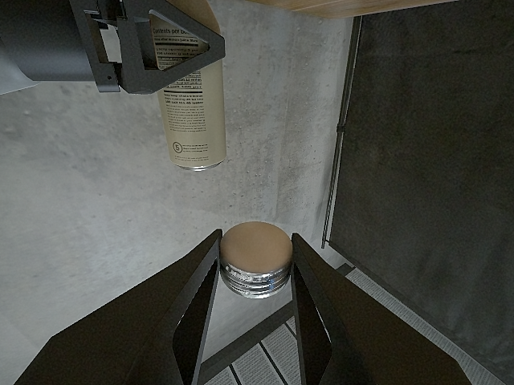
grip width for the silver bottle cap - 3.6 cm
